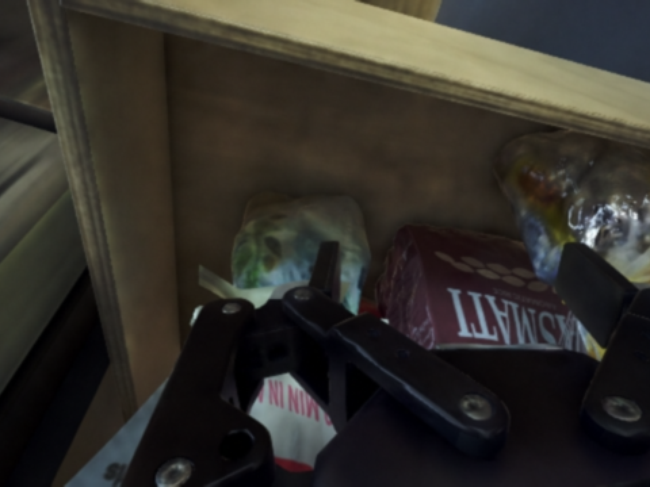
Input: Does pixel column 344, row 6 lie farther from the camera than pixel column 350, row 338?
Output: Yes.
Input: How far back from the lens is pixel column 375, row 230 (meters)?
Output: 0.294 meters.
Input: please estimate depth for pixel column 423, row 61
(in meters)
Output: 0.146 meters.
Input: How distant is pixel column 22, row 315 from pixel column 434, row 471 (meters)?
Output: 0.220 meters.
